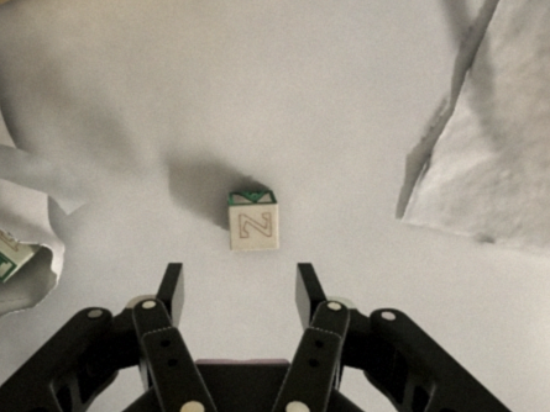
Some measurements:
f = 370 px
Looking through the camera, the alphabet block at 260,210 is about 22.2 centimetres away.
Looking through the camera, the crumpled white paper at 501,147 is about 25.8 centimetres away.
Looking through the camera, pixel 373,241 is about 27.2 centimetres away.
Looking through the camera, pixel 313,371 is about 10.5 centimetres away.
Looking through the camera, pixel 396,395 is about 13.5 centimetres away.
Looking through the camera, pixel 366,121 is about 24.5 centimetres away.
